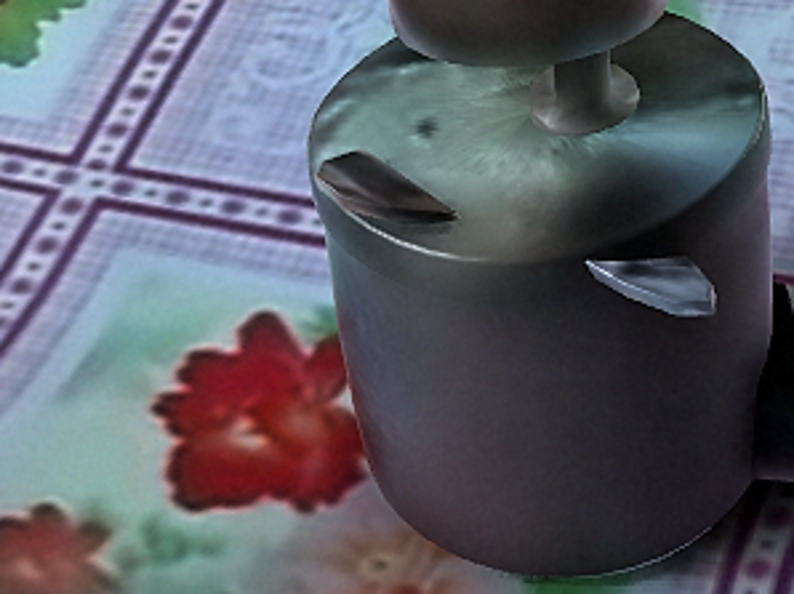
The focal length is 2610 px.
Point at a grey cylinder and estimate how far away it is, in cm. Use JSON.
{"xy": [531, 363], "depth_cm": 32.7}
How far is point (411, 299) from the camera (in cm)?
32.8
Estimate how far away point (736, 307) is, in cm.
33.6
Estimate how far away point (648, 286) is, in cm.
31.2
